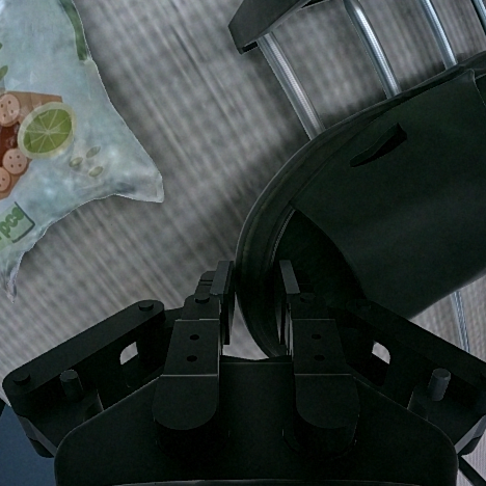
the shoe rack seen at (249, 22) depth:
13 centimetres.
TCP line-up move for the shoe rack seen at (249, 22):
0 centimetres left, 12 centimetres up.
